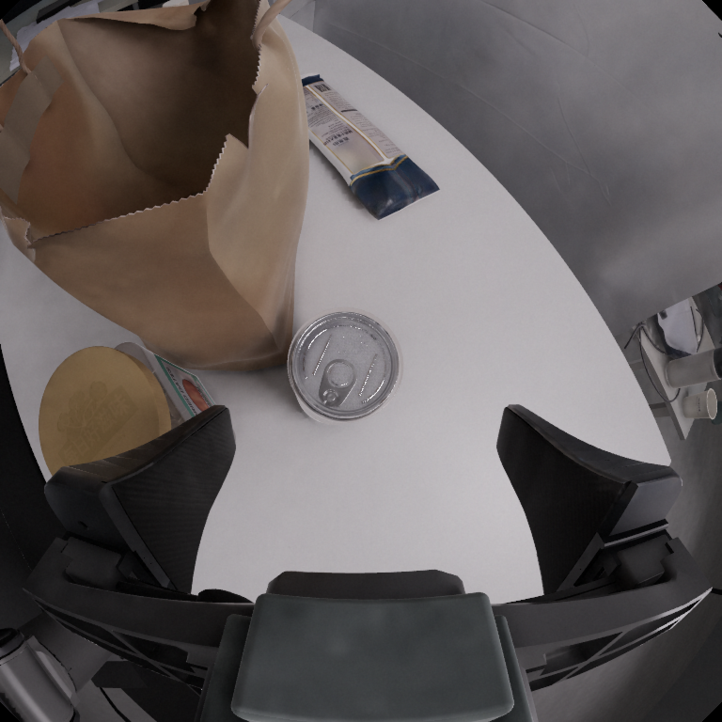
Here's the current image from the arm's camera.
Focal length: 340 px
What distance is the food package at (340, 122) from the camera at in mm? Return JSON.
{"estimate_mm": 367}
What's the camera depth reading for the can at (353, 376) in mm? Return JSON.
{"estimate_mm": 208}
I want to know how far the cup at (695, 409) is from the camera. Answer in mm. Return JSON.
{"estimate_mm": 536}
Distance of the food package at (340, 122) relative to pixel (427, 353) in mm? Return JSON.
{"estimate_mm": 314}
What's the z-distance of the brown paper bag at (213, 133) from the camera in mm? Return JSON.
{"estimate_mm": 259}
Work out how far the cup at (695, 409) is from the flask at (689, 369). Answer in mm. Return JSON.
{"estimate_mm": 117}
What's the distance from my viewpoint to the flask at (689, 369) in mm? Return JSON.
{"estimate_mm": 517}
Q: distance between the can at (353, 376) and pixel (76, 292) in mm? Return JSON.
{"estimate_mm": 156}
